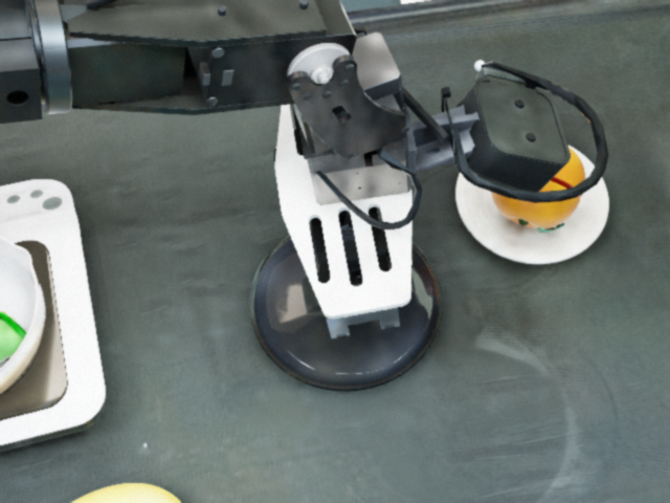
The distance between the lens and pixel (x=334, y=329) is 48.1 centimeters.
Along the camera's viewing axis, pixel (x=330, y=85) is 39.7 centimeters out.
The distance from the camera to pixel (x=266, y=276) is 62.9 centimeters.
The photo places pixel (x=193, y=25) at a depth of 36.6 centimeters.
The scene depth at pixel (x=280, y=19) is 37.7 centimeters.
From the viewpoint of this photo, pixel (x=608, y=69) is 72.4 centimeters away.
